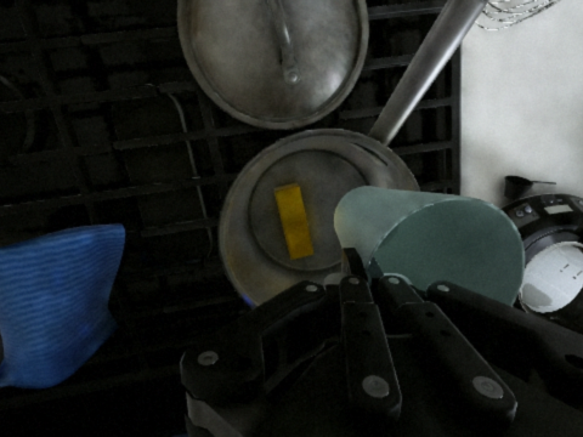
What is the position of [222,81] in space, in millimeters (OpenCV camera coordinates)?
(-71, -144, 323)

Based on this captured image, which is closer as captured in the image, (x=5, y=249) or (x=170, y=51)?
(x=5, y=249)

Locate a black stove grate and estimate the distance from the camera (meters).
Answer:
(452, 115), 0.351 meters

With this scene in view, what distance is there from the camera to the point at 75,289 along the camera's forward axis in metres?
0.309

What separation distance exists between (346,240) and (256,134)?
261mm

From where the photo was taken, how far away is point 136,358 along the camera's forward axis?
450mm

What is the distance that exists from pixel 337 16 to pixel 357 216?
242mm

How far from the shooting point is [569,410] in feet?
0.220

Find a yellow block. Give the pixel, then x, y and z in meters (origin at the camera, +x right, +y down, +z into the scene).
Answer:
(286, 194), at (-0.005, -0.026, 0.330)

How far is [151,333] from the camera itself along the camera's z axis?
0.466 m

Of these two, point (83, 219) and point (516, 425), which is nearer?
point (516, 425)

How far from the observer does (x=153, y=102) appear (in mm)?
359

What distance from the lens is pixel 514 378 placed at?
77mm

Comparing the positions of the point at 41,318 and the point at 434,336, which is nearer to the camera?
the point at 434,336

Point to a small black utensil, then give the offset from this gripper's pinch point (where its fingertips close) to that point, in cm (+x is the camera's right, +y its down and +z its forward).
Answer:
[518,188], offset (27.1, -6.6, 21.9)

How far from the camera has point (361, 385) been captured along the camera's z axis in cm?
6.8

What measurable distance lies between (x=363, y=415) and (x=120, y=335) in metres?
0.503

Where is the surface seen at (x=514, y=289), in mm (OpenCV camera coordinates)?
(119, 38, 153)

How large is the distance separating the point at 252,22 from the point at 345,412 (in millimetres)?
336

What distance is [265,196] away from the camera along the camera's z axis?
1.168 feet

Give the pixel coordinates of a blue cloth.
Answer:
(28, 296)
